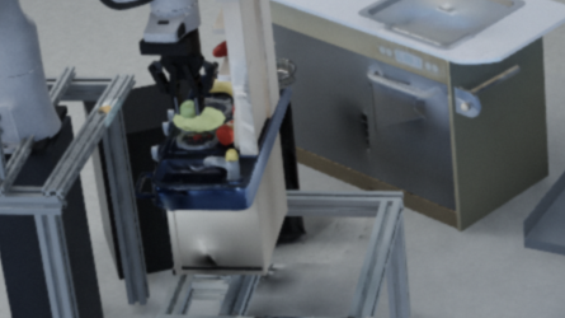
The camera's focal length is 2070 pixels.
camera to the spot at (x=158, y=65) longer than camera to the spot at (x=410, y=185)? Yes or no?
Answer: No.
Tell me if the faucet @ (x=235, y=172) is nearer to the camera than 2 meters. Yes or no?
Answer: No.
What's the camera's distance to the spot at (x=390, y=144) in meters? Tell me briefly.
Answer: About 4.54 meters from the camera.
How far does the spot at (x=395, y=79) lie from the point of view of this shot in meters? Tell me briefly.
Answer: 4.43 meters from the camera.
